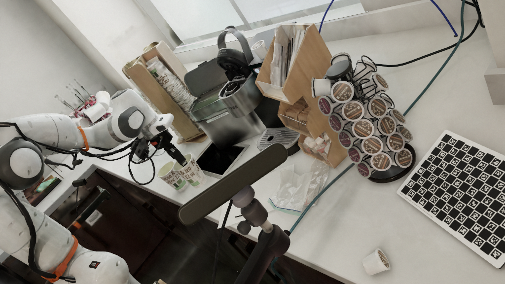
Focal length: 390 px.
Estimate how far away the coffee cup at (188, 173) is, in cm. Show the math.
Physical size ≈ 7.0 cm
Endpoints: (183, 178), (198, 165)
Apparent size = √((198 - 183)² + (178 - 165)²) = 20 px
Distance from the camera = focal length · physical size / apparent size = 390 · 7.0 / 20 = 136.5 cm
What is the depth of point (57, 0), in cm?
258.7
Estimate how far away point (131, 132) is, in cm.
119.4
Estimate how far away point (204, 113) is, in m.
1.557
